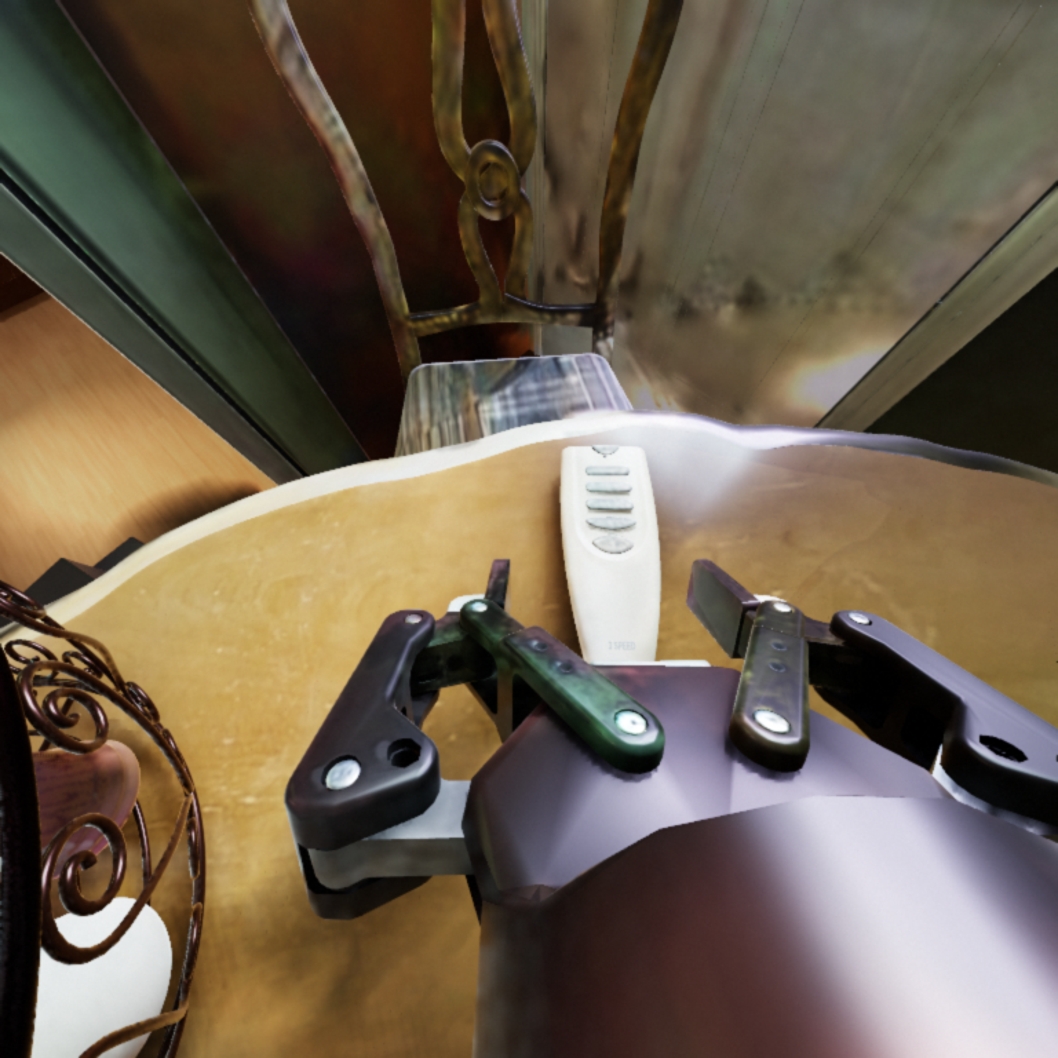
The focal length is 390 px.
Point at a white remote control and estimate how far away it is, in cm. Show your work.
Pixel: (626, 610)
Edge pixels: (565, 557), (659, 551)
Apparent span = √((659 - 565)² + (557 - 551)²) = 94 px
Actual span ≈ 4.7 cm
Depth = focal length · actual span / apparent span = 390 · 4.7 / 94 = 19.5 cm
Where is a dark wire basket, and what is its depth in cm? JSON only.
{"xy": [33, 876], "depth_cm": 7.2}
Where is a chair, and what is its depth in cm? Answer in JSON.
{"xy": [550, 391], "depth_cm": 66.2}
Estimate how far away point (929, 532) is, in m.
0.219
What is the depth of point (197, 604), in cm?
21.0
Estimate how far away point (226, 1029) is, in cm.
14.2
